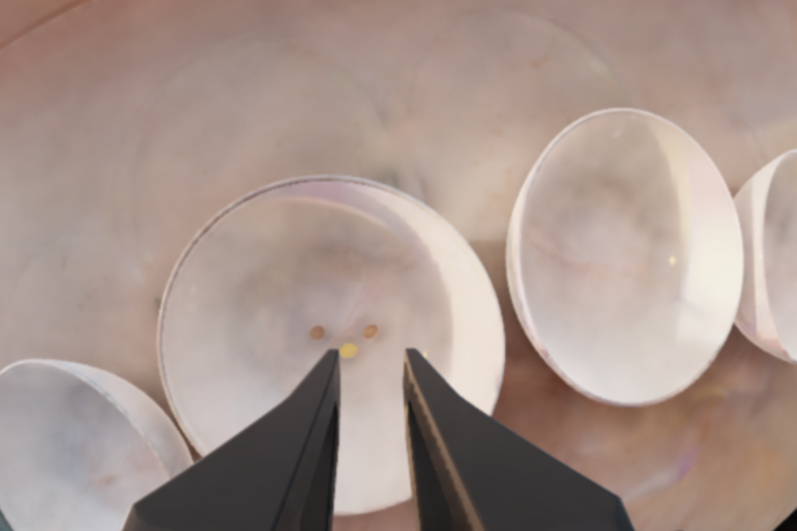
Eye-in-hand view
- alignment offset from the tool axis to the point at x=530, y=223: right 74 mm, up 9 mm
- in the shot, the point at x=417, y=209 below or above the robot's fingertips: above
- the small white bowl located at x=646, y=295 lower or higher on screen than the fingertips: higher
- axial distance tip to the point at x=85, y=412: 32 mm
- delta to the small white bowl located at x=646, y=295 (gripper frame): right 140 mm, down 24 mm, forward 63 mm
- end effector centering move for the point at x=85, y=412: left 150 mm, down 77 mm
